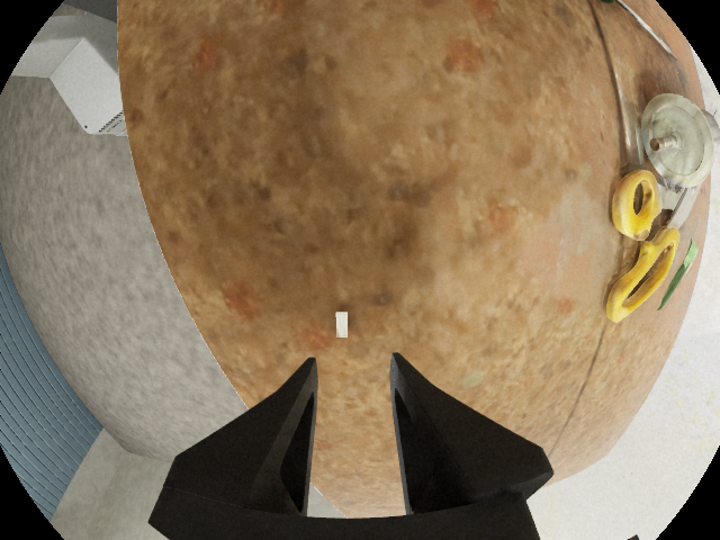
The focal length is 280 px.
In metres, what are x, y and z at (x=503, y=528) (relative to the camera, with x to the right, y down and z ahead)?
(0.024, 0.043, 0.027)

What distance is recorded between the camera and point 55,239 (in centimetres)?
85.7

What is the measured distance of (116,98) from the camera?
38.4cm

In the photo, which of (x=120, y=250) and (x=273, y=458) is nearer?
(x=273, y=458)

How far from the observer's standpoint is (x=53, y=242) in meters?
0.863

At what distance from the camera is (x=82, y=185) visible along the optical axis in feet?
2.545

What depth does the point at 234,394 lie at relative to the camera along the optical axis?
122.7cm

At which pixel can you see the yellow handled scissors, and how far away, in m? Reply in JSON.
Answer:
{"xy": [633, 222], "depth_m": 0.108}

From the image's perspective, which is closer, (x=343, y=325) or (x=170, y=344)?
(x=343, y=325)

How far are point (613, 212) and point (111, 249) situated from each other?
1.519 metres

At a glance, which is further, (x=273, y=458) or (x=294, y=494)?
(x=294, y=494)

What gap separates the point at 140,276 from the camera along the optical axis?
0.961m

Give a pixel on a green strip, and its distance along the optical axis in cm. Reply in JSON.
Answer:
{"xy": [668, 294], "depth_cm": 13.9}

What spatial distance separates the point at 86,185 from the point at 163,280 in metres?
0.641

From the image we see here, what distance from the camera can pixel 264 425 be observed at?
0.057 m

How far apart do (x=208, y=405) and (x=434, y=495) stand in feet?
5.480

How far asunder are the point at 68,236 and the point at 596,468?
2.235 metres

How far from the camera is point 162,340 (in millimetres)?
1095

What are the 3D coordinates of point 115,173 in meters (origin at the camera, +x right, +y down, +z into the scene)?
(-1.023, -0.402, 0.781)
